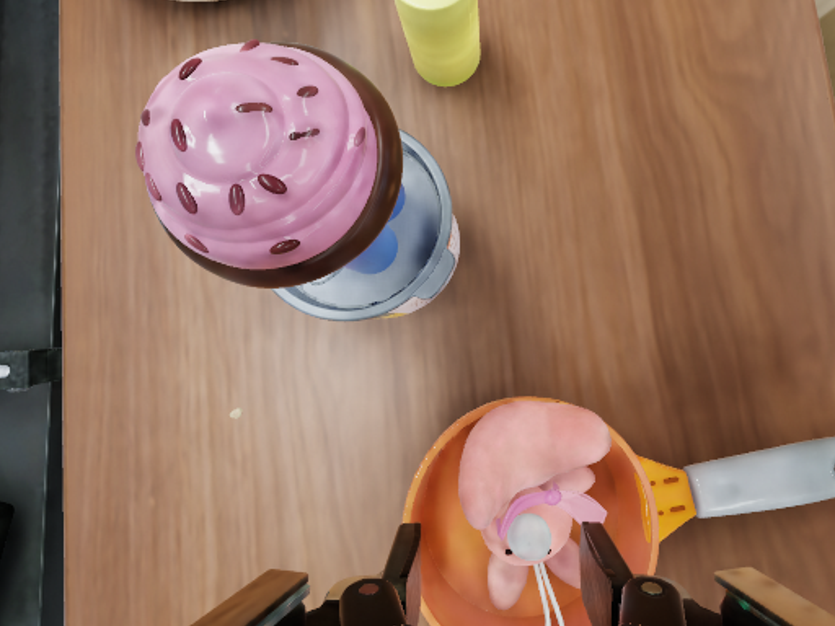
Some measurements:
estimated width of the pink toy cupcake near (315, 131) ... 2 inches
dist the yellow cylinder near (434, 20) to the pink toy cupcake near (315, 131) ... 4 inches
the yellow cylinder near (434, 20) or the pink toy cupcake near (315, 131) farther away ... the yellow cylinder
